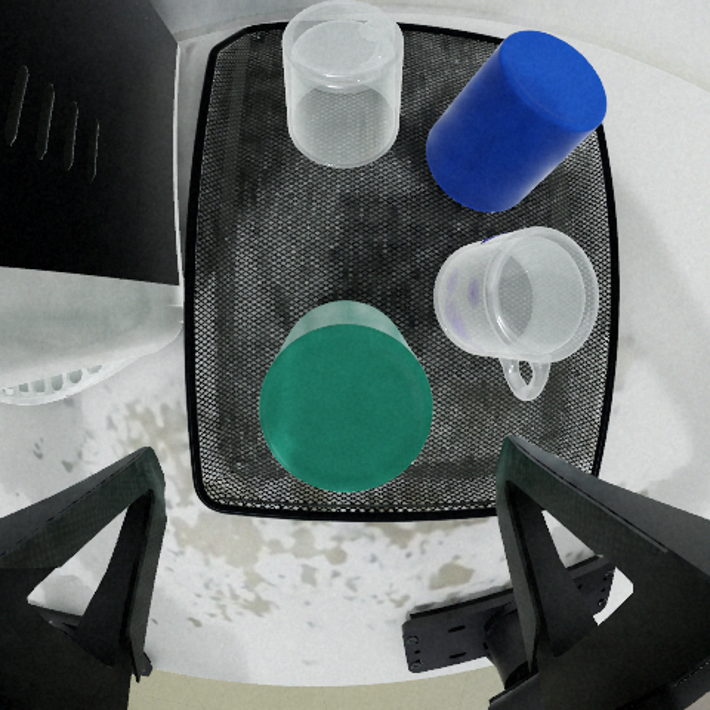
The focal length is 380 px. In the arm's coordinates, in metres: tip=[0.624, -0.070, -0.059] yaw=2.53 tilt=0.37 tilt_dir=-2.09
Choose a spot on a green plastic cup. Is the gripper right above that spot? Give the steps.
Green plastic cup: at (336, 404)
Where the gripper would land: (329, 437)
Gap right in the picture ≈ 0.003 m
Gap up in the picture ≈ 0.010 m
Picture right, in the arm's axes = (cos(yaw), sin(yaw)) = (cos(2.53), sin(2.53)) = (-0.819, 0.574)
Picture up, in the arm's axes = (-sin(yaw), cos(yaw)) = (-0.574, -0.819)
Move = gap right · picture right + gap up · picture up = 0.003 · (-0.819, 0.574) + 0.010 · (-0.574, -0.819) = (-0.008, -0.006) m
Target = tip + move = (0.624, -0.070) + (-0.008, -0.006) = (0.616, -0.076) m
Length of the move = √((-0.008)² + (-0.006)²) = 0.010 m
Lined up (within 0.02 m)? 0.010 < 0.02, so yes
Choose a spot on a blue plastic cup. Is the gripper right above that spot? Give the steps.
Blue plastic cup: at (514, 90)
Where the gripper would land: (329, 437)
Gap right in the picture ≈ 0.077 m
Gap up in the picture ≈ 0.130 m
Picture right, in the arm's axes = (cos(yaw), sin(yaw)) = (cos(2.53), sin(2.53)) = (-0.819, 0.574)
Picture up, in the arm's axes = (-sin(yaw), cos(yaw)) = (-0.574, -0.819)
Move = gap right · picture right + gap up · picture up = 0.077 · (-0.819, 0.574) + 0.130 · (-0.574, -0.819) = (-0.138, -0.062) m
Target = tip + move = (0.624, -0.070) + (-0.138, -0.062) = (0.486, -0.132) m
Length of the move = √((-0.138)² + (-0.062)²) = 0.151 m
Lined up (within 0.02 m)? 0.151 ≥ 0.02, so no
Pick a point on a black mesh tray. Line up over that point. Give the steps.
Black mesh tray: at (329, 216)
Where the gripper would land: (329, 437)
Gap right in the picture ≈ -0.001 m
Gap up in the picture ≈ 0.101 m
Picture right, in the arm's axes = (cos(yaw), sin(yaw)) = (cos(2.53), sin(2.53)) = (-0.819, 0.574)
Picture up, in the arm's axes = (-sin(yaw), cos(yaw)) = (-0.574, -0.819)
Move = gap right · picture right + gap up · picture up = -0.001 · (-0.819, 0.574) + 0.101 · (-0.574, -0.819) = (-0.057, -0.083) m
Target = tip + move = (0.624, -0.070) + (-0.057, -0.083) = (0.567, -0.153) m
Length of the move = √((-0.057)² + (-0.083)²) = 0.101 m
Lined up before the move (within 0.02 m)? 0.101 ≥ 0.02, so no
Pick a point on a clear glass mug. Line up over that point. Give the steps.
Clear glass mug: at (552, 292)
Where the gripper would land: (329, 437)
Gap right in the picture ≈ 0.100 m
Gap up in the picture ≈ 0.048 m
Picture right, in the arm's axes = (cos(yaw), sin(yaw)) = (cos(2.53), sin(2.53)) = (-0.819, 0.574)
Picture up, in the arm's axes = (-sin(yaw), cos(yaw)) = (-0.574, -0.819)
Move = gap right · picture right + gap up · picture up = 0.100 · (-0.819, 0.574) + 0.048 · (-0.574, -0.819) = (-0.109, 0.018) m
Target = tip + move = (0.624, -0.070) + (-0.109, 0.018) = (0.515, -0.052) m
Length of the move = √((-0.109)² + 0.018²) = 0.110 m
Lined up before the move (within 0.02 m)? 0.110 ≥ 0.02, so no
